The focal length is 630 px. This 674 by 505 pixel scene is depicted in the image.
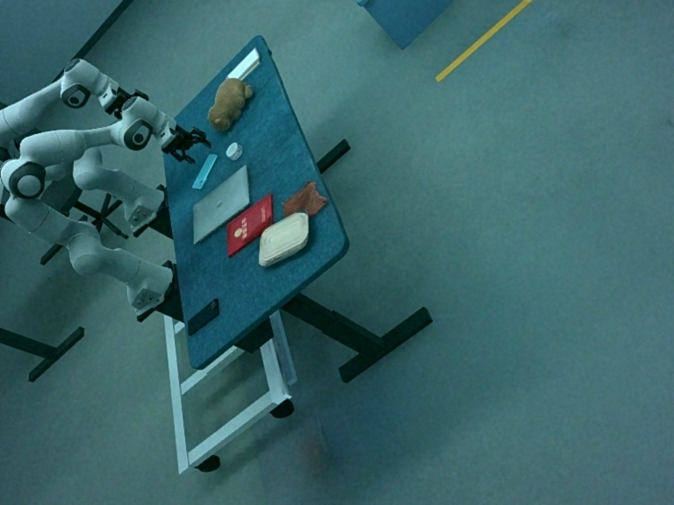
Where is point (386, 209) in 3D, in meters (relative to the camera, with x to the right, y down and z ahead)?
(0.230, -0.201, 2.929)

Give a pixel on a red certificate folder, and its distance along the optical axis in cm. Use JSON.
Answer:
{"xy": [252, 219], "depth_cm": 226.5}

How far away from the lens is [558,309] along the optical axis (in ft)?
7.087

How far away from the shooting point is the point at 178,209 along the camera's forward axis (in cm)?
268.0

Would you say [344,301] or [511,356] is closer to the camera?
[511,356]

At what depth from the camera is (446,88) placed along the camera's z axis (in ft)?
9.935

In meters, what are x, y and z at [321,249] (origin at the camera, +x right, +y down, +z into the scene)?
(-0.048, -0.010, 1.964)

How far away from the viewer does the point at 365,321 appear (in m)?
2.707

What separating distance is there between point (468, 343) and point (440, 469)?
458 mm

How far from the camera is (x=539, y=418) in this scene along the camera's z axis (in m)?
2.038

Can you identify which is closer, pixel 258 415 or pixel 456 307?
pixel 456 307

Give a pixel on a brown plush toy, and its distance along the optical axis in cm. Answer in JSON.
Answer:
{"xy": [232, 107], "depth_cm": 265.6}

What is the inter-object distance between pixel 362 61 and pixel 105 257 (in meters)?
1.999

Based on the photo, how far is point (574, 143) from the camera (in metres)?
2.418

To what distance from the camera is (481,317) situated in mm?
2344

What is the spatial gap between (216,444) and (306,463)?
421 mm

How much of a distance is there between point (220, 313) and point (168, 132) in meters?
0.666

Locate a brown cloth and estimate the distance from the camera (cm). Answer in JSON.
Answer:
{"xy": [305, 197], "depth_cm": 211.8}

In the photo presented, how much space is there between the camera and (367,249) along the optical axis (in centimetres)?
289.4

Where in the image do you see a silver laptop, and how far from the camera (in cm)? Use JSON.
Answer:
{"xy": [225, 197], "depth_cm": 244.5}

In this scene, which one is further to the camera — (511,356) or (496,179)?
(496,179)
